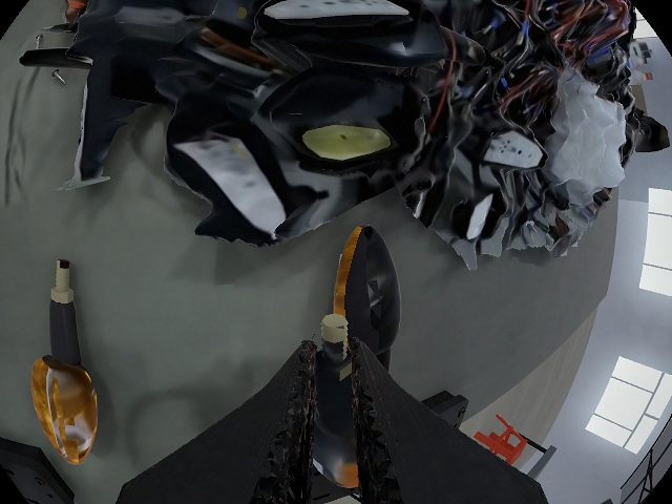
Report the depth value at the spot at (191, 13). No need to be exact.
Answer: I'd estimate 9 centimeters.
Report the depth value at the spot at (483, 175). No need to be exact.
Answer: I'd estimate 20 centimeters.
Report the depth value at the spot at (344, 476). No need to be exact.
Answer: I'd estimate 10 centimeters.
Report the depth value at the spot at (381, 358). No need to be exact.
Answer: I'd estimate 15 centimeters.
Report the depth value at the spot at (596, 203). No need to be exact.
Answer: I'd estimate 23 centimeters.
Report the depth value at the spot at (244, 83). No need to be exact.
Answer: I'd estimate 12 centimeters.
